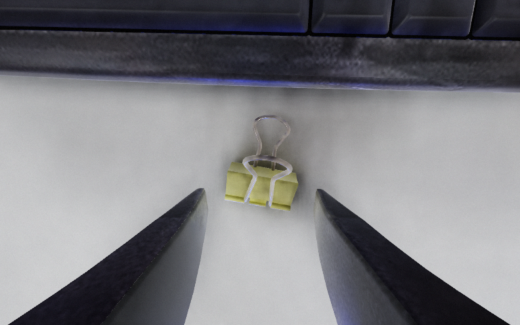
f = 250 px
Which way must you shift to be aligned with the point at [507, 185]: left or right? right
How far does the hand need to go straight ahead to be even with the point at [477, 181], in millimetres? 15
If the gripper were to line up with the point at [477, 181], would it shift left or right? right
Distance of the yellow clip from the lens, in millimetres? 92
In this image, is the point at [95, 131] less than 100 millimeters from the tips of the fingers? Answer yes or no. yes
